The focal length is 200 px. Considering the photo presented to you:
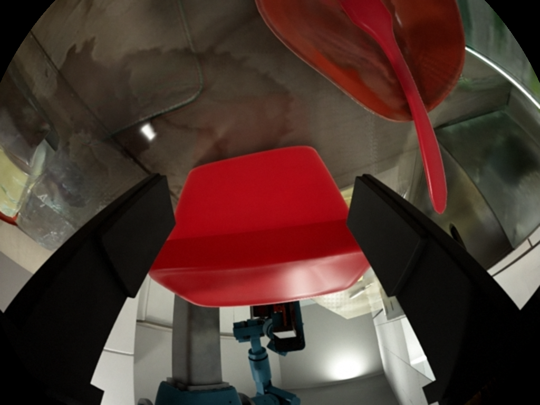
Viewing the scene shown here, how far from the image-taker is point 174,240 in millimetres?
119

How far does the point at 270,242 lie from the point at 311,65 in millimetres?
97

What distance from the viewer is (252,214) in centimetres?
14.2

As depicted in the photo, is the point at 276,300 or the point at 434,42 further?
the point at 276,300

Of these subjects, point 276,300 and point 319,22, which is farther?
point 276,300

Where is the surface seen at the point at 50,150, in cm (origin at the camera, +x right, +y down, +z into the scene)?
(-26.9, -6.4, 13.8)

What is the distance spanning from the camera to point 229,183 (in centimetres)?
16.9

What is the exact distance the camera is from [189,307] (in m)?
0.53

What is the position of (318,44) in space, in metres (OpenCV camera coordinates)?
(0.033, -0.107, 0.106)

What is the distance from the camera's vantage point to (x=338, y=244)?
0.11 meters

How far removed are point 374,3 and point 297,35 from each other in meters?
0.06

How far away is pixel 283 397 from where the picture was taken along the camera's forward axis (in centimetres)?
53.8

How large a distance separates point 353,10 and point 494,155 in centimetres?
22.0

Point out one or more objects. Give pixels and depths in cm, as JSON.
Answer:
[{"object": "red box lid", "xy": [226, 280], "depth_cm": 13.1}, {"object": "red pastry brush", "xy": [366, 13], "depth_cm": 7.9}]

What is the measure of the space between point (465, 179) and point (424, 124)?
0.374 feet

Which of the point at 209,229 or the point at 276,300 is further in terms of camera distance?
the point at 276,300

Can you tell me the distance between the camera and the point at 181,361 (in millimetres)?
426

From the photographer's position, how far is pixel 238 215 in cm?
14.3
